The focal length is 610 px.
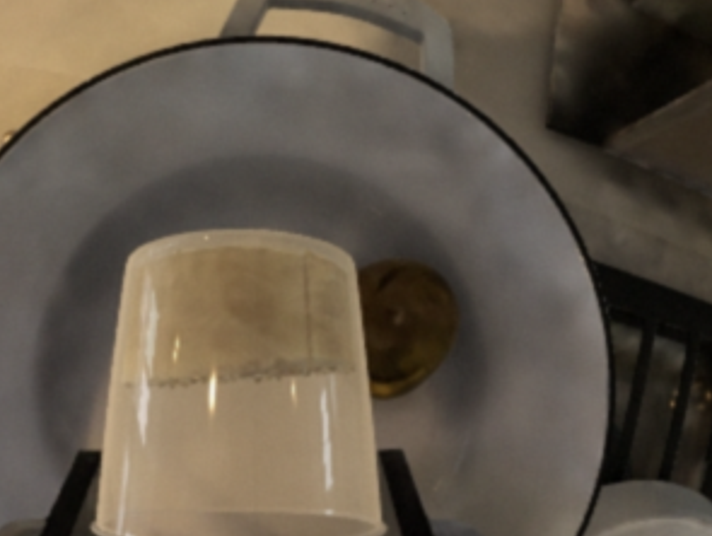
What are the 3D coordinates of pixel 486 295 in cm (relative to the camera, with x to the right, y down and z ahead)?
(5.8, 1.2, 26.9)

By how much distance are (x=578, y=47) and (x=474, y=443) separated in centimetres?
26.1

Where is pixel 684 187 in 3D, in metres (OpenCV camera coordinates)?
(0.228, -0.058, 0.385)

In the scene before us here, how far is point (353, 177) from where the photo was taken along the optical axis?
282mm

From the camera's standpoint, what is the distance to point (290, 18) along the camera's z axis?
353 mm

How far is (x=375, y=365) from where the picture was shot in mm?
249

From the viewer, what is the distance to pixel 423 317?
9.59 inches

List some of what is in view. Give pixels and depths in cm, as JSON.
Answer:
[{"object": "brown panels", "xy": [703, 117], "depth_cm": 28.8}, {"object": "hob grate", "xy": [693, 312], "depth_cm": 32.5}, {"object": "clear cup", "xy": [259, 447], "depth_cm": 10.9}]

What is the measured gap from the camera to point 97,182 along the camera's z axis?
0.765 feet

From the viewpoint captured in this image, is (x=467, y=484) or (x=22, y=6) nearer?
(x=467, y=484)

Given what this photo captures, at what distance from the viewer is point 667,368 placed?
37.5 cm

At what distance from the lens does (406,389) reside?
0.255 metres

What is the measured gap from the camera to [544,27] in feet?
1.243

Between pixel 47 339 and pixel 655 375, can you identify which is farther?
pixel 655 375

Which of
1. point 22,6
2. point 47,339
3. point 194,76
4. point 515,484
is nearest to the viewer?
point 194,76

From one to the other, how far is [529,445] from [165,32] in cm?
30.0

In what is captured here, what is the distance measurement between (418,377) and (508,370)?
1.66 inches

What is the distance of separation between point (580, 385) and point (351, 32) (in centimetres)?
24.9
